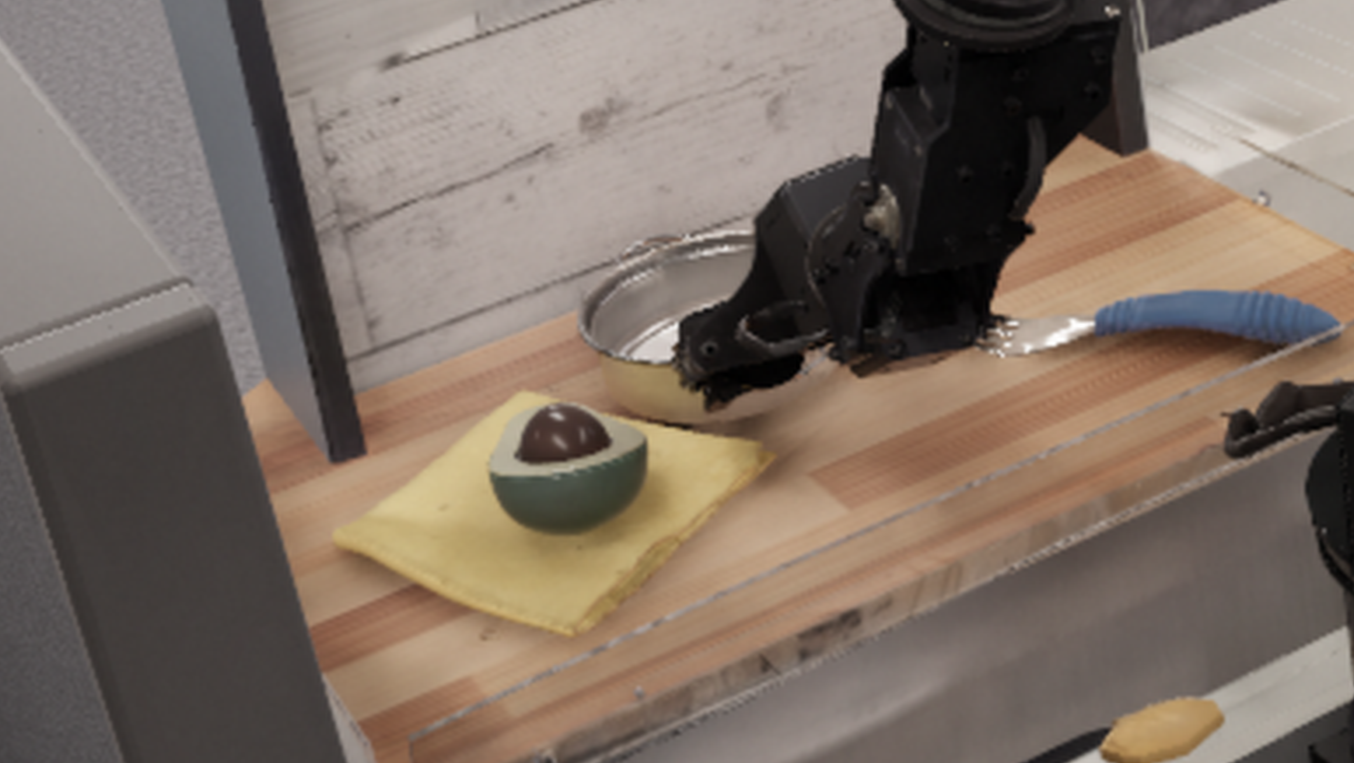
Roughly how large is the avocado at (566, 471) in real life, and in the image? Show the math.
Real size ≈ 4.3 cm
Edges: (542, 531), (592, 409)
Size in the image = sqrt((592 - 542)^2 + (531 - 409)^2) = 132 px
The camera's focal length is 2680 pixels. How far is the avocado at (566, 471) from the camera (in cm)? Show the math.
Depth = focal length * real size / size in the image = 2680 * 4.3 / 132 = 87.3 cm
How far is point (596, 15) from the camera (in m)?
1.003
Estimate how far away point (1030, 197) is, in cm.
71.1
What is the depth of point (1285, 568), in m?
0.922
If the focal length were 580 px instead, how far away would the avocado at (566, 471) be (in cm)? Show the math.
Depth = focal length * real size / size in the image = 580 * 4.3 / 132 = 18.9 cm
